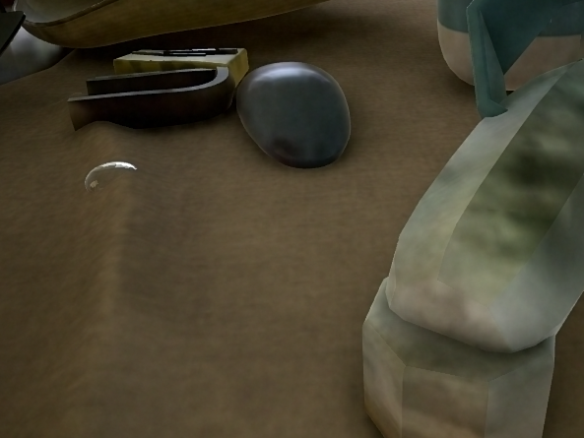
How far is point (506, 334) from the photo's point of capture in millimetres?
94

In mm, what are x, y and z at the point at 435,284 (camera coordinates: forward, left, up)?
(96, -23, -11)

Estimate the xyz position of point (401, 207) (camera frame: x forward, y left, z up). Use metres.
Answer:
(0.194, -0.036, 0.004)

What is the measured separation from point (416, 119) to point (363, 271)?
12.1 centimetres

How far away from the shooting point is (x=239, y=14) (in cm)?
34.0

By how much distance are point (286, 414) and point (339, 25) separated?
381 mm

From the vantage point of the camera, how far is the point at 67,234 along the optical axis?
0.196 m

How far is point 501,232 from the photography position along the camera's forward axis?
0.098m

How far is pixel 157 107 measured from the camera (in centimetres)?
26.9

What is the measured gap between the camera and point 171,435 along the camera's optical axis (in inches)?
4.68

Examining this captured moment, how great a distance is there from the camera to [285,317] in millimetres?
149

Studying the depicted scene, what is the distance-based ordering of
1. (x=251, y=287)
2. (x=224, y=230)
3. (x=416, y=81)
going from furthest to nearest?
(x=416, y=81)
(x=224, y=230)
(x=251, y=287)

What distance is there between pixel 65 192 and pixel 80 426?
125 mm

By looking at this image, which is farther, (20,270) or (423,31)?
(423,31)

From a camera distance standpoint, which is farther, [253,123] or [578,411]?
[253,123]

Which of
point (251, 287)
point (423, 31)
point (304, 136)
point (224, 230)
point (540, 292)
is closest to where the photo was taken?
point (540, 292)

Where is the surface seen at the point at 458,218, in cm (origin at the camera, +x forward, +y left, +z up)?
(10.1, -2.8, 0.0)

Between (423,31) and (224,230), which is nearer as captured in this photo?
(224,230)

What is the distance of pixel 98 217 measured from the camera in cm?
19.8

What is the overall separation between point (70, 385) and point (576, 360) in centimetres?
10.4

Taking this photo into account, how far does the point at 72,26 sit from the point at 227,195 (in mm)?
207

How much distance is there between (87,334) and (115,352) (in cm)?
1.2

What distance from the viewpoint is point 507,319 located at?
93 mm
